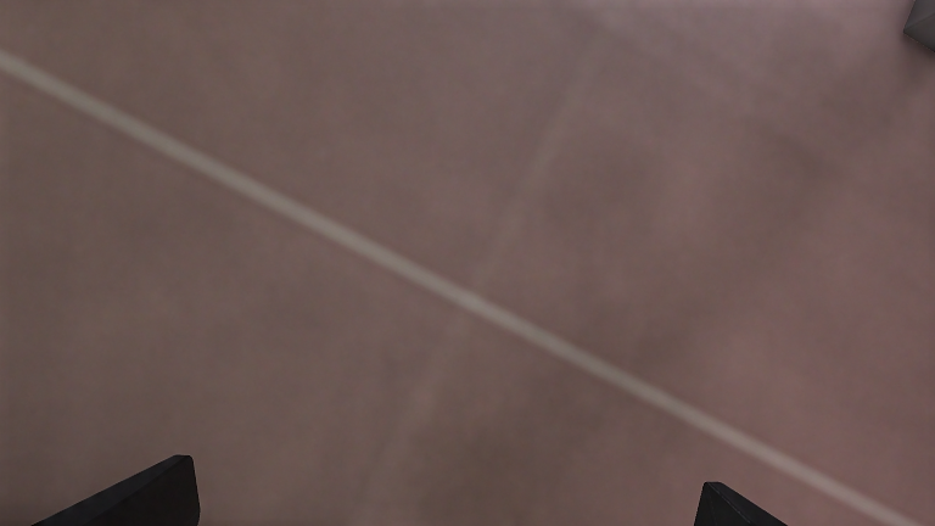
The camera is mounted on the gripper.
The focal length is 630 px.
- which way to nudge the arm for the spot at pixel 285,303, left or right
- Left.
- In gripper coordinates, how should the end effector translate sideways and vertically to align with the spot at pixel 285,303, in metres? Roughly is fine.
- 0.07 metres left / 0.03 metres down.
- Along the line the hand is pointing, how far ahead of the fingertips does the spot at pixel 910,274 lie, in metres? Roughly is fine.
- About 0.20 metres.
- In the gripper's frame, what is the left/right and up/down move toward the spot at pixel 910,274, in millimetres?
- 215 millimetres right / 39 millimetres down.
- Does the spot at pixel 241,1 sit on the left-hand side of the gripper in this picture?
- Yes.
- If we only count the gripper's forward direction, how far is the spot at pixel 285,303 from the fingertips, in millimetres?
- About 143 millimetres.
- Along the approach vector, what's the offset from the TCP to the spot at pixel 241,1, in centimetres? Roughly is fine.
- About 20 centimetres.
